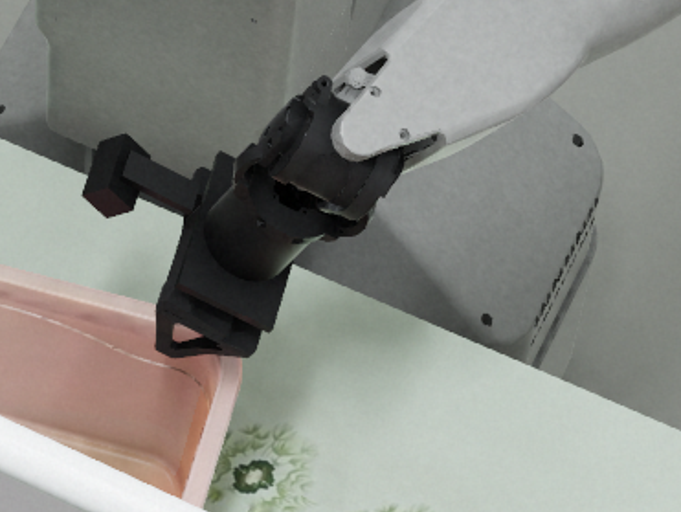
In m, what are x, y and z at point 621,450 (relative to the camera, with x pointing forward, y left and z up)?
(2.899, -0.187, -0.130)

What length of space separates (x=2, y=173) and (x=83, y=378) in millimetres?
223

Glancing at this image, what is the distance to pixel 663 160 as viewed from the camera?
387.5 centimetres

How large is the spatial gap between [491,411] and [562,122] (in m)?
0.583

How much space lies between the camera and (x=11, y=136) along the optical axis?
3427mm

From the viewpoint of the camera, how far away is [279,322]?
9.611 feet

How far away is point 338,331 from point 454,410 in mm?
96

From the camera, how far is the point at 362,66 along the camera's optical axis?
100.25 inches

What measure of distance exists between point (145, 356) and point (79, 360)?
1.91 inches

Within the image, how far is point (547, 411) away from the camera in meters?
2.909

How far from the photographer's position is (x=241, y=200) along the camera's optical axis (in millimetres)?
2569

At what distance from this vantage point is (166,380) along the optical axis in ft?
9.130

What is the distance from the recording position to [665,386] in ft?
12.350

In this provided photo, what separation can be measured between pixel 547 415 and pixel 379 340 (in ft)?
0.409

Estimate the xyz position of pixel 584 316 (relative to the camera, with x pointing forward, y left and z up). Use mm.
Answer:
(3793, -213, -53)

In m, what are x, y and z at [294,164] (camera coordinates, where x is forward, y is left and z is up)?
(2.507, 0.027, 0.053)

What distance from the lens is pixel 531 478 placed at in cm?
288.4

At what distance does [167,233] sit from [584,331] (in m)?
0.896
